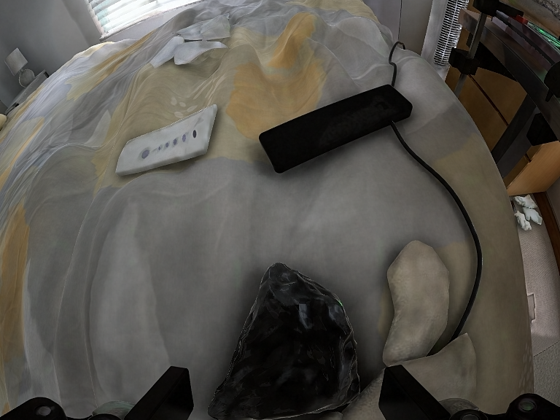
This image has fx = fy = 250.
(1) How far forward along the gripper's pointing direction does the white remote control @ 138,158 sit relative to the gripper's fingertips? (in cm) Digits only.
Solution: 13.5
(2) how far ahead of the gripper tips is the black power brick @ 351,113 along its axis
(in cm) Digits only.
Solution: 12.1
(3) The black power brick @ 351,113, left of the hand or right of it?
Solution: right
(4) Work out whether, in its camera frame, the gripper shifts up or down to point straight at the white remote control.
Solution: up
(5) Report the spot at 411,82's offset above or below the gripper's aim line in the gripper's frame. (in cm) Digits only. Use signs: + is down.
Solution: -24.6
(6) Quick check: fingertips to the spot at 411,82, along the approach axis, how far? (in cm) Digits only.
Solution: 14.1
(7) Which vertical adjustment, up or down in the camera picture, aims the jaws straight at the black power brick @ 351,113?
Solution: up
